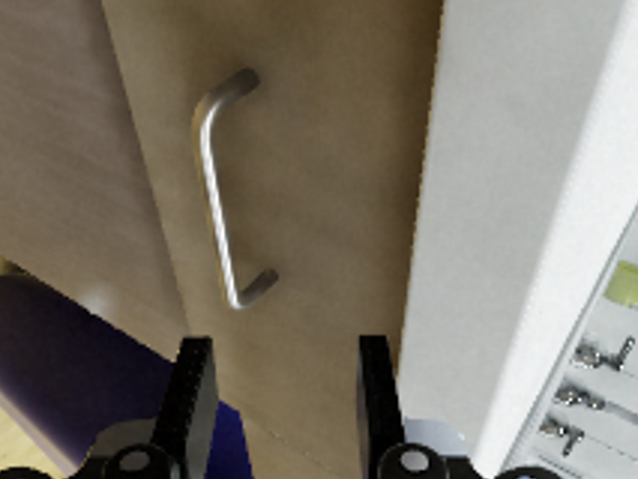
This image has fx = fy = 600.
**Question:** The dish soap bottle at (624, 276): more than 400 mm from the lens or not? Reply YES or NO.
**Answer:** YES

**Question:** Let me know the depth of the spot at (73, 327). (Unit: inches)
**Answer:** That's 35.5 in.

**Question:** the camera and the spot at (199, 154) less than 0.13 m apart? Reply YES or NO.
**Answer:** NO

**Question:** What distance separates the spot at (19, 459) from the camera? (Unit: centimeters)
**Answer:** The spot at (19, 459) sits about 121.9 cm away.

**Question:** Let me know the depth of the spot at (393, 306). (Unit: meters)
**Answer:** It's 0.250 m away.

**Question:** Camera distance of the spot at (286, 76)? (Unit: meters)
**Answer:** Close to 0.213 m.

